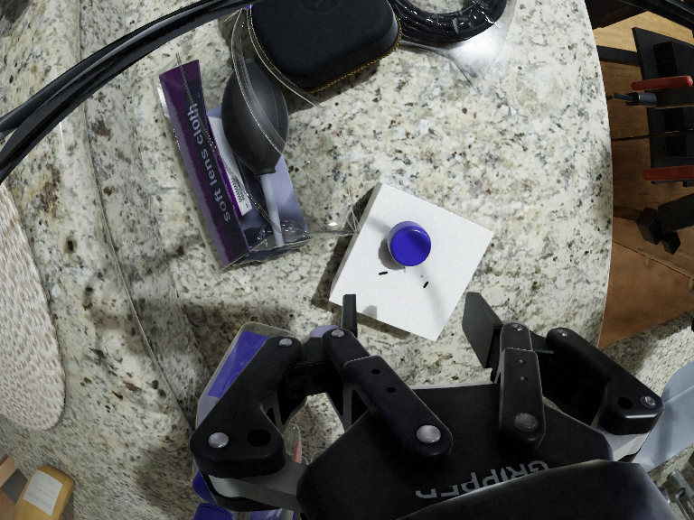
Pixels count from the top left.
whats closer to the camera point (179, 425) or the purple packaging near (196, 88)
Reply in plain English.

The purple packaging near (196, 88) sits closer.

whats closer to the camera point (639, 98) or point (100, 355)
Reply in plain English.

Point (100, 355) sits closer.

whats closer to the camera point (140, 309) or point (549, 445)
Reply in plain English.

Point (549, 445) sits closer.

whats closer to the camera point (109, 362) or point (434, 56)
Reply in plain English.

Point (109, 362) sits closer.

how far away is point (109, 362) from the purple packaging near (196, 88)
Reply in plain English.

Estimated: 21.7 cm.

